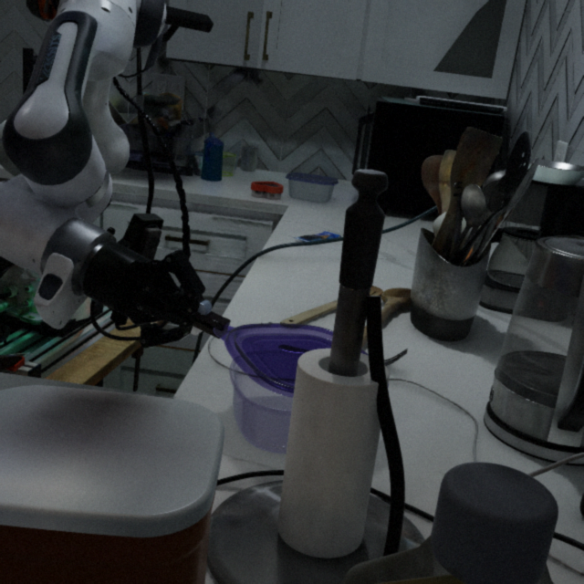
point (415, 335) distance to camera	1.19 meters
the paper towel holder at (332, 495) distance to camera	0.58 meters
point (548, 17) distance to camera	1.94 meters
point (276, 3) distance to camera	2.29 meters
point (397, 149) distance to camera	2.09 meters
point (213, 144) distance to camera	2.37 meters
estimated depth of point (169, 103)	2.40 meters
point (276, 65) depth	2.35 meters
